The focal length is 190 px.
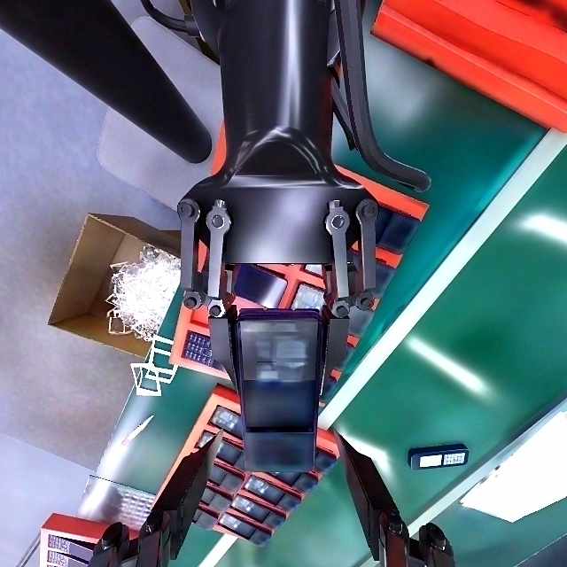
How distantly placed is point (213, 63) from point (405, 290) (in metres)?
0.865

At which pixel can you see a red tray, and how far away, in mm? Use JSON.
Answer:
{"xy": [53, 528], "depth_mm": 463}

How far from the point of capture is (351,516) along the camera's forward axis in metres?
0.496

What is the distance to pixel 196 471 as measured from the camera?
0.322ft

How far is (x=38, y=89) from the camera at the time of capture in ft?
2.684

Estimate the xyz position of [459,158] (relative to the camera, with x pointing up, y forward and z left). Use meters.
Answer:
(0.180, 0.274, -0.252)

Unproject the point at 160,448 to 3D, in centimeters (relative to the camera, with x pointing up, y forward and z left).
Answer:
(-37.0, 42.7, 27.5)

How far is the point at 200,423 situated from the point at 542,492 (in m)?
0.822

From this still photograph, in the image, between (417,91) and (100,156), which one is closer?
(417,91)

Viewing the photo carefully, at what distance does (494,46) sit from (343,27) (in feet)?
1.121

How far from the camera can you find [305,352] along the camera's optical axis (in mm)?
119

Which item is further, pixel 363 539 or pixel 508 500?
pixel 363 539

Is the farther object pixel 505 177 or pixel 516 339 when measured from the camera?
pixel 516 339

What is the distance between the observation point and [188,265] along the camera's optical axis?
8.8cm

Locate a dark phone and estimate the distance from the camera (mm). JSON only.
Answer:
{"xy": [287, 437], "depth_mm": 133}

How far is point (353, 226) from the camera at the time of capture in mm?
89

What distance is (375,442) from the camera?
0.426 m

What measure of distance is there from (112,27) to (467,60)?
47.5 centimetres

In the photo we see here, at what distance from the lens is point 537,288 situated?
329 mm
